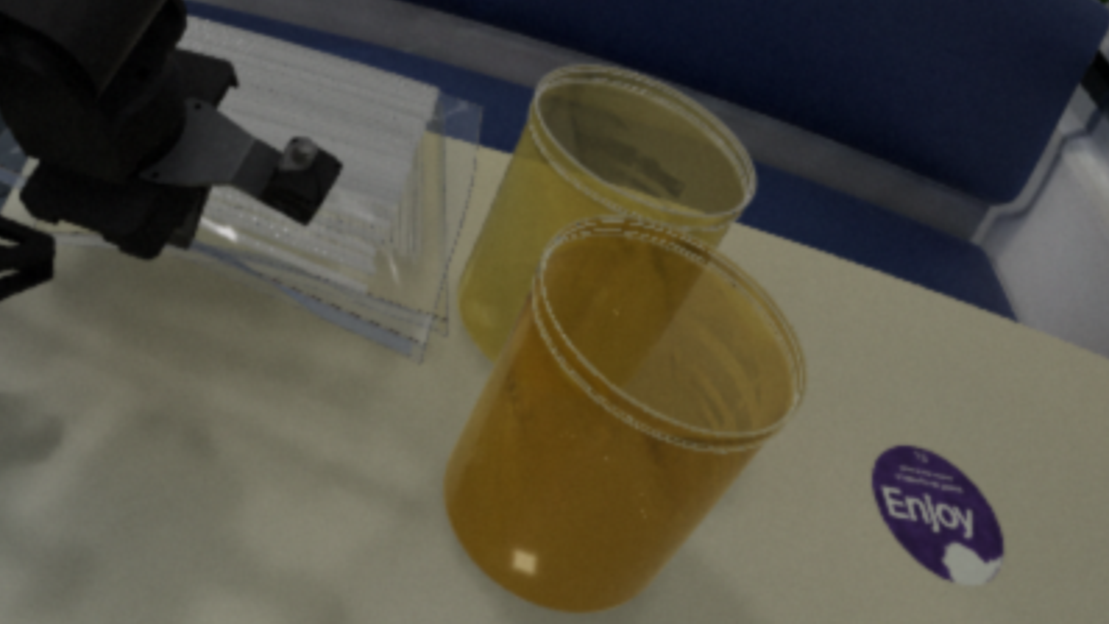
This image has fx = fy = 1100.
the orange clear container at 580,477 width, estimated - 0.133 meters.
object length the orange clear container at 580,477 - 0.212 meters.
